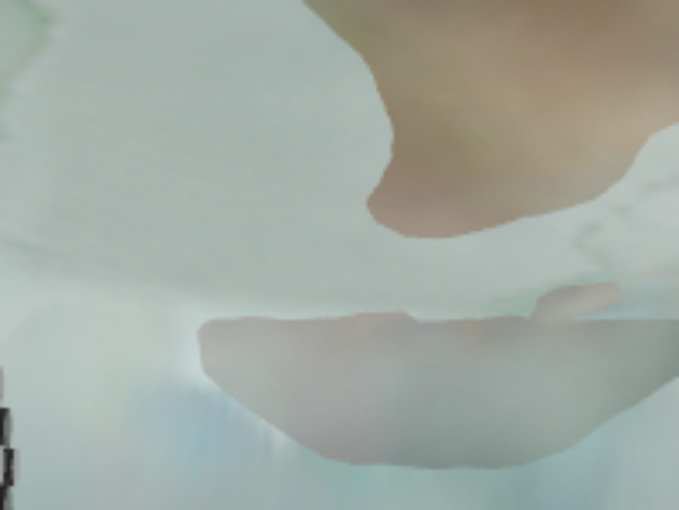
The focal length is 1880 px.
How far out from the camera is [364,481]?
0.656 ft

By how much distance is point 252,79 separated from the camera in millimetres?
158

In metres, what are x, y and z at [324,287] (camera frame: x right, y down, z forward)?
(-0.002, 0.003, 0.191)

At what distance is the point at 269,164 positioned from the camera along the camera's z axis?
0.170m

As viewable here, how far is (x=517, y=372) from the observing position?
19.8cm

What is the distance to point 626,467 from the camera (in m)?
0.199

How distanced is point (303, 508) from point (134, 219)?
0.128 ft

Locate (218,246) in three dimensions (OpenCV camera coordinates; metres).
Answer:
(-0.012, -0.001, 0.184)

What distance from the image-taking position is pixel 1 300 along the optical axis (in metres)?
0.192

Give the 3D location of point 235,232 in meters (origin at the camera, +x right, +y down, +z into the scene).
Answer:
(-0.010, -0.002, 0.181)

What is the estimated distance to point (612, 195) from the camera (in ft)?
0.570

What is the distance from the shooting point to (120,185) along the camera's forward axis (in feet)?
0.569

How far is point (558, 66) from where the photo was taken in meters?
0.153
